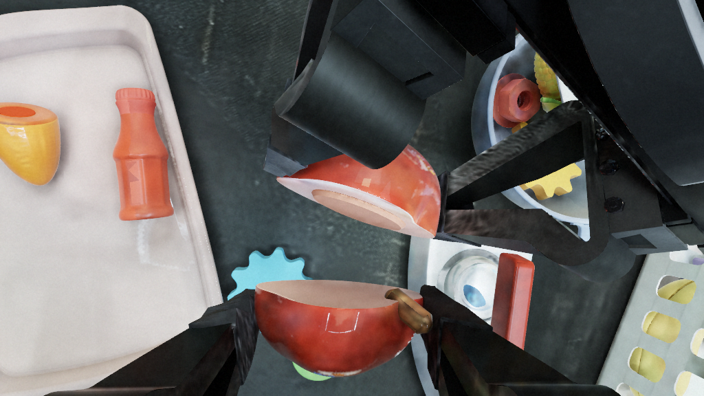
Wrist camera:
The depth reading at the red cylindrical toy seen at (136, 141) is 8.1 inches.
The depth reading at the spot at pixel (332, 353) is 4.1 inches.
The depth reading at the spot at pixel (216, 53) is 9.3 inches.
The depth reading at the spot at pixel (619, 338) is 10.2 inches.
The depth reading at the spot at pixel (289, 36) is 9.5 inches.
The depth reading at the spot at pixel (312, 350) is 4.1 inches.
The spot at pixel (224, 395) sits 4.3 inches from the camera.
